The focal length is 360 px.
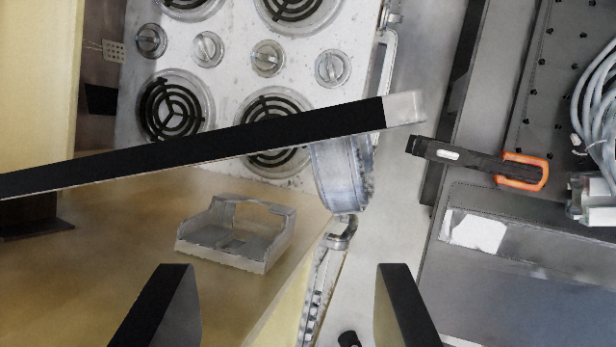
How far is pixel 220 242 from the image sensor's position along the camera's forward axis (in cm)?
27.2

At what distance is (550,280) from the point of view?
33.1 centimetres

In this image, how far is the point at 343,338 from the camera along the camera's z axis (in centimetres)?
109.3

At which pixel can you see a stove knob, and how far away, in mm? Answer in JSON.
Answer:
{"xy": [327, 70], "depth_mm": 489}

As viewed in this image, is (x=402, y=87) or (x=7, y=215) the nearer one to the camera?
(x=7, y=215)

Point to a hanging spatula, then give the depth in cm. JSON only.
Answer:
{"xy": [103, 44], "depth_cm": 46.0}

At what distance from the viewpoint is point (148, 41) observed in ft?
1.76

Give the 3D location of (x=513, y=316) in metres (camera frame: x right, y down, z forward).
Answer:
(0.195, 0.136, 0.342)

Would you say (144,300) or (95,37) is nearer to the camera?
(144,300)

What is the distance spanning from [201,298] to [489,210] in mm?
266

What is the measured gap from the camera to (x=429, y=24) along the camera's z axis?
38.51 inches

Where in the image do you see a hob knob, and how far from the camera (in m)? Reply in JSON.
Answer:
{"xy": [209, 51], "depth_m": 0.524}

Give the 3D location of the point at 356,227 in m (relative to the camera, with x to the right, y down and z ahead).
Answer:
(0.076, 0.085, 0.565)

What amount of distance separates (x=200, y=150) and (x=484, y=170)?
279 mm

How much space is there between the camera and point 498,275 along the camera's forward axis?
13.43 inches

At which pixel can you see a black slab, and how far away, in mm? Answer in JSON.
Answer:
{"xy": [336, 134], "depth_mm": 99}

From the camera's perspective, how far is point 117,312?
0.18 m

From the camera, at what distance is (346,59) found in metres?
0.49

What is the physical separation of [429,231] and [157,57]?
465 mm

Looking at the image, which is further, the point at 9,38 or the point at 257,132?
the point at 9,38

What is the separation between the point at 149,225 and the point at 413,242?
2.915 feet
